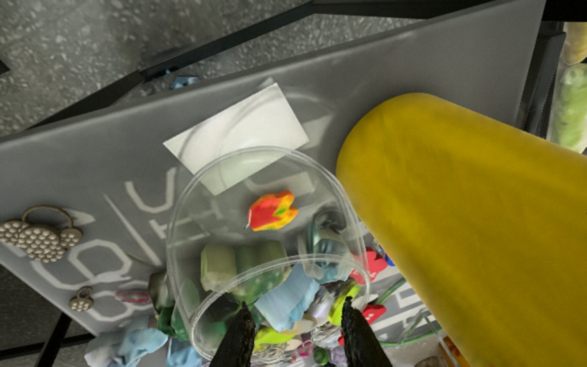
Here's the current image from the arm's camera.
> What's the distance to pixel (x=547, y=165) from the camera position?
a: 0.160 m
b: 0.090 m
b
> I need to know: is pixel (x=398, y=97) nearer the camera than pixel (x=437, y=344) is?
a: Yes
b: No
a
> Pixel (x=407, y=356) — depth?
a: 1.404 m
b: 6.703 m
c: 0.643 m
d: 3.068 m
a
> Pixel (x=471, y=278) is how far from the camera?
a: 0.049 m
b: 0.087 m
b
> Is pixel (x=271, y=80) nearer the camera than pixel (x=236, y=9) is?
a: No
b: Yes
b
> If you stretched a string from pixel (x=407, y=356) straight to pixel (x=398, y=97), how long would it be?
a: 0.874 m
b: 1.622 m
b
